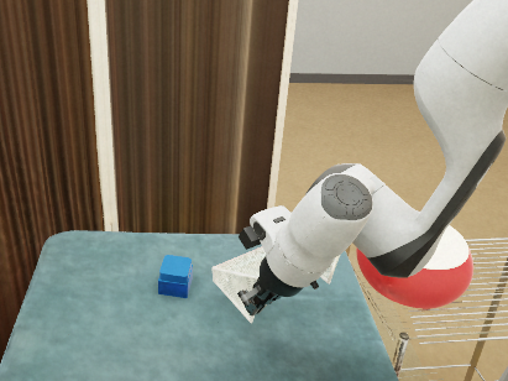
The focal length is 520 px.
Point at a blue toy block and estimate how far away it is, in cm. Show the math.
Location: (178, 269)
Edges: (172, 296), (178, 256)
Size in pixels = sqrt((178 - 172)^2 + (296 - 256)^2) = 40 px
Actual size: about 8.3 cm
Distance = focal length * actual size / size in pixels = 520 * 8.3 / 40 = 107.9 cm
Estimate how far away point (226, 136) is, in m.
1.541
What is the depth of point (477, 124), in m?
0.609
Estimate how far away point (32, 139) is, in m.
1.214
